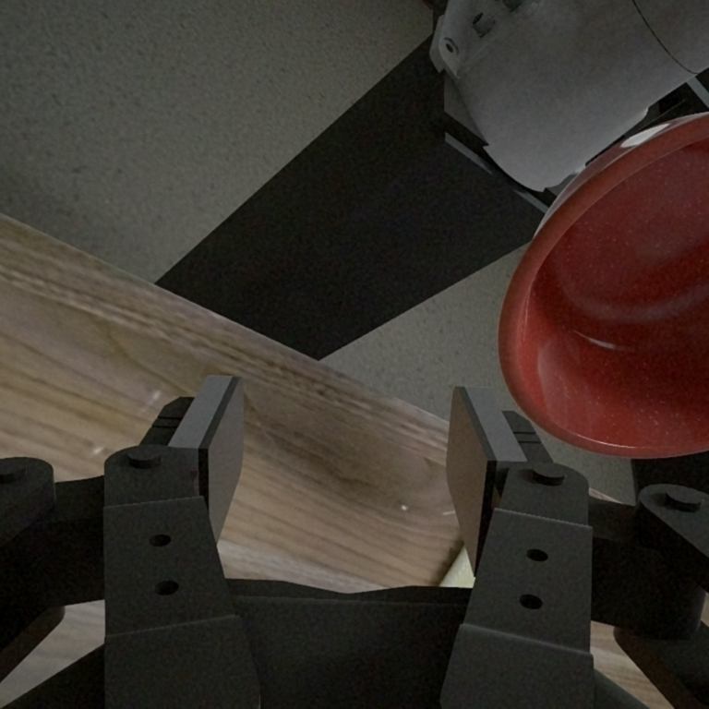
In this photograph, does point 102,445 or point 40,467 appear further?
point 102,445

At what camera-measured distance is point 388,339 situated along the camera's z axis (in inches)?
70.78

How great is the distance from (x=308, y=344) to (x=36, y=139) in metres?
0.820

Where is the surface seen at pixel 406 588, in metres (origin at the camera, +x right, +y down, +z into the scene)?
(0.006, 0.028, 0.091)

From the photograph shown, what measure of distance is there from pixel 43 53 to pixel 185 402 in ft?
4.996

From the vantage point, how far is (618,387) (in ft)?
1.128

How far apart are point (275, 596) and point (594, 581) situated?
0.051 m

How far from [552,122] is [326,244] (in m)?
0.226

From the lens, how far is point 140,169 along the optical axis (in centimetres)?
149.6

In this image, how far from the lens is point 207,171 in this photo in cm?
161.0

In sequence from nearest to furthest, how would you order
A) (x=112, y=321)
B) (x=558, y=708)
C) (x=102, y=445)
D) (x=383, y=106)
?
(x=558, y=708) → (x=102, y=445) → (x=112, y=321) → (x=383, y=106)

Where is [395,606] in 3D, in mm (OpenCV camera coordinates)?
(5, 29, 86)

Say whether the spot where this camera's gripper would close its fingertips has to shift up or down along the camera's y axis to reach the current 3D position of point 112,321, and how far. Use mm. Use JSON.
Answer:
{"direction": "up", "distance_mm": 31}

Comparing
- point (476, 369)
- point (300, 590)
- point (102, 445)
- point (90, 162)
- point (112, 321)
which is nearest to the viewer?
point (300, 590)

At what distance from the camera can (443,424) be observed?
0.455 meters

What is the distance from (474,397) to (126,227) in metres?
1.375

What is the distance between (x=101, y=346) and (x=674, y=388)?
10.03 inches

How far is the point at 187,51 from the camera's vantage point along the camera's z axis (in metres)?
1.701

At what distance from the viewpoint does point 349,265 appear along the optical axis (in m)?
0.720

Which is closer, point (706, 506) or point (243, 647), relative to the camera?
point (243, 647)

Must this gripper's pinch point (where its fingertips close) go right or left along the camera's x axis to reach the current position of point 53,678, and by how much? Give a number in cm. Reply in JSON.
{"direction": "left", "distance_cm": 2.8}

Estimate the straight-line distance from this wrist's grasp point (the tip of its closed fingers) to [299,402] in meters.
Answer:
0.234

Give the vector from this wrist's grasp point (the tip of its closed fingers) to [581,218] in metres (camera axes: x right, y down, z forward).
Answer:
(0.096, -0.073, 0.161)

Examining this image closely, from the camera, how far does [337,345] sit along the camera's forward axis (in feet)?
2.792

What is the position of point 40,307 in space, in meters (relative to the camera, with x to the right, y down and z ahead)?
(-0.130, -0.019, 0.315)

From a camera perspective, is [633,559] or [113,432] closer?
[633,559]

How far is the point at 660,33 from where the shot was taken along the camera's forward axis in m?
0.509
